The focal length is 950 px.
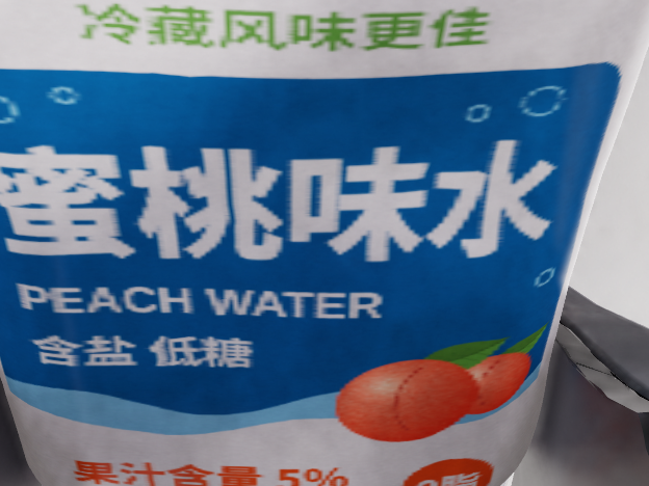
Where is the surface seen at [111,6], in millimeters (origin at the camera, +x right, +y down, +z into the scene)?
(-14, -16, 64)

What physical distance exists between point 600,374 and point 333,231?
0.103 ft

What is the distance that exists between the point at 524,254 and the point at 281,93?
1.11 inches

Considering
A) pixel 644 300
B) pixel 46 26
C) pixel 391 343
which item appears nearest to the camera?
pixel 46 26

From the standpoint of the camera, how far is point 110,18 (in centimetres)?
6.5

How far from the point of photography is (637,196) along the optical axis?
0.690 feet

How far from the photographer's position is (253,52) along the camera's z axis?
6.6 cm

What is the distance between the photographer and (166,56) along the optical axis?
0.07m

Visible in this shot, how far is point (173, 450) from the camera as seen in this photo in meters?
0.10

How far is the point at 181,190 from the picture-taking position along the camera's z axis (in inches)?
2.99

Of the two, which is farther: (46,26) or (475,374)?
(475,374)

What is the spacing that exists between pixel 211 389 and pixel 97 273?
0.056ft

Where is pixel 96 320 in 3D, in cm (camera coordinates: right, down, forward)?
(-2.1, 0.7, 8.6)

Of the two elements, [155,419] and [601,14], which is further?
[155,419]

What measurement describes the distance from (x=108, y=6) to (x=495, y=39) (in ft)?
0.09

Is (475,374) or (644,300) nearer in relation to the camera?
(475,374)

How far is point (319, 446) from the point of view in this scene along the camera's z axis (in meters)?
0.10

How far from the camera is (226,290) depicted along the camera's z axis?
0.08 meters

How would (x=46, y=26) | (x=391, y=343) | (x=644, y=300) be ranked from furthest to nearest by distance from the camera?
1. (x=644, y=300)
2. (x=391, y=343)
3. (x=46, y=26)

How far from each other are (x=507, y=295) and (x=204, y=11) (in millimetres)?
39

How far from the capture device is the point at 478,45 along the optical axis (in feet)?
0.22

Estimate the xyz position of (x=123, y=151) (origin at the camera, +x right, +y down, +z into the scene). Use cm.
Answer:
(-1.6, -0.7, 7.3)
